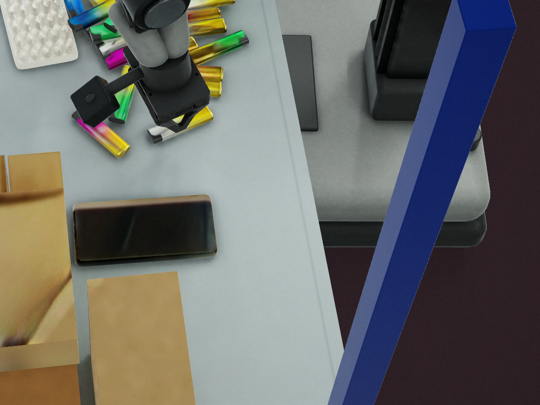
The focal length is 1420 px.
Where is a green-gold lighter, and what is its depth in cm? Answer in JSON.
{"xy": [219, 47], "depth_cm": 176.4}
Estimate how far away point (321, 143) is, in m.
2.369
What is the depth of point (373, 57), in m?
2.377
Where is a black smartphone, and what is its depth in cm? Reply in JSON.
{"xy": [190, 223], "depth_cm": 162.9}
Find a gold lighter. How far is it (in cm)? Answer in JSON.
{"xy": [199, 26], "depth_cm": 177.8}
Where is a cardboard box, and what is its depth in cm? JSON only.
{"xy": [131, 344], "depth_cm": 137.2}
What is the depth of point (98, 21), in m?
1.763
